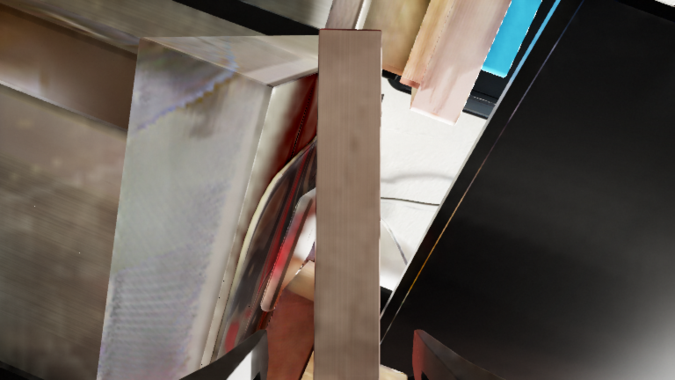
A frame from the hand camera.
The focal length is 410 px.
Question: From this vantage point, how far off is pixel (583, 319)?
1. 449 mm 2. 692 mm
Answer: 1

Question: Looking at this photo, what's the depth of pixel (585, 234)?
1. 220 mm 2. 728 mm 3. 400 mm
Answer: 3

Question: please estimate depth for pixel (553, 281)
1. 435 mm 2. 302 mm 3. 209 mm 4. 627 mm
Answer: 1

